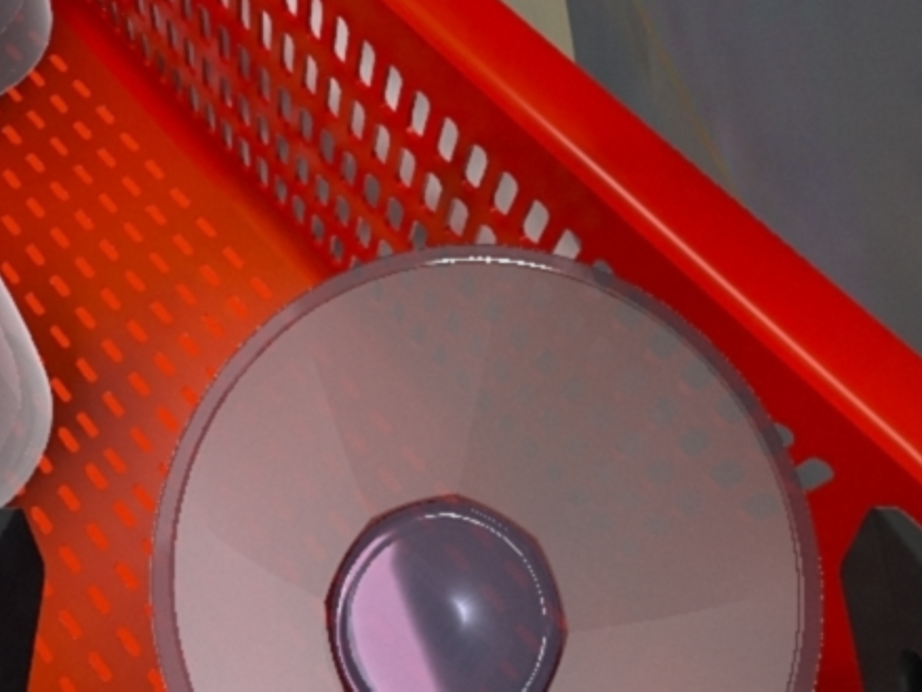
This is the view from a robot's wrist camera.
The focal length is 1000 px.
> gap between jaw tips and the spot at pixel (510, 137)?
7.0 centimetres
> How far forward of the tool tip is the spot at pixel (226, 66), along the tool axis?
13.8 centimetres
> Find the left/right offset of the spot at pixel (226, 66) relative to the tips of the gripper.
left by 4.5 centimetres
